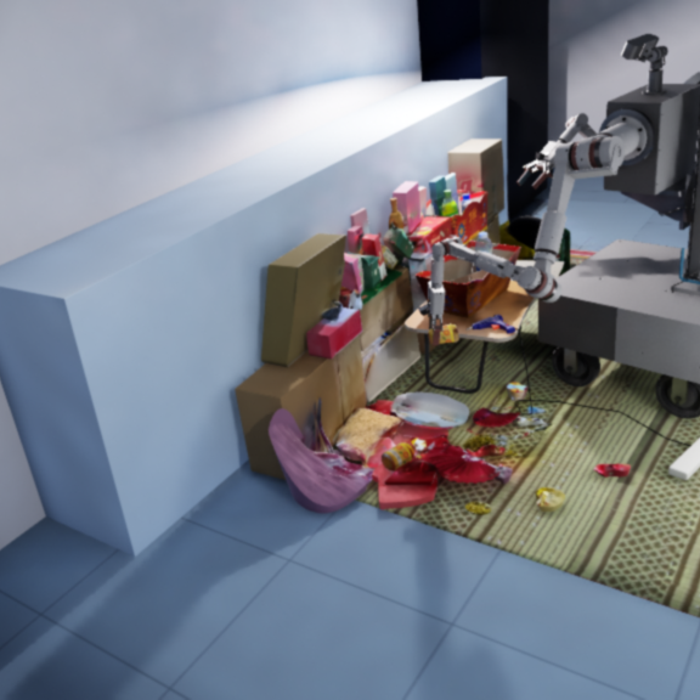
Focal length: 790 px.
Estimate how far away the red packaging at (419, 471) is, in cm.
242.6
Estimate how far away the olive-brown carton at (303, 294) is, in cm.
266.5
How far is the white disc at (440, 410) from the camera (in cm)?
277.0
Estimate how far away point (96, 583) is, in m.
2.261
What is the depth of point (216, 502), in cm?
252.3
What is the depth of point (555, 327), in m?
2.671
